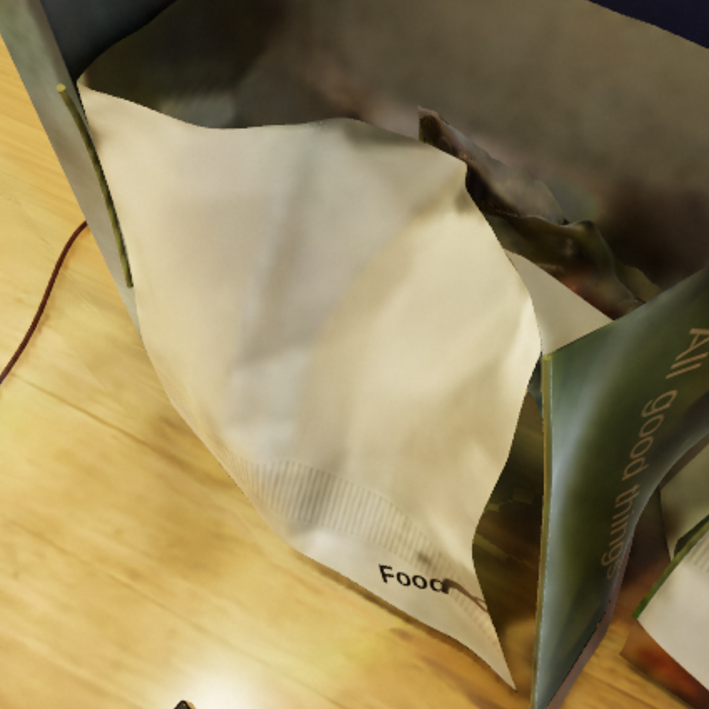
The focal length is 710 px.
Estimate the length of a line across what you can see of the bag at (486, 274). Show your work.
Real size ≈ 57.8 cm
Edge pixels: (158, 13), (703, 447)
Apparent size = √((703 − 158)² + (447 − 13)²) = 697 px
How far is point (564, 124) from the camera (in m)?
0.690
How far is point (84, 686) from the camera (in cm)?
67.5
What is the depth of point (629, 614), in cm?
74.3
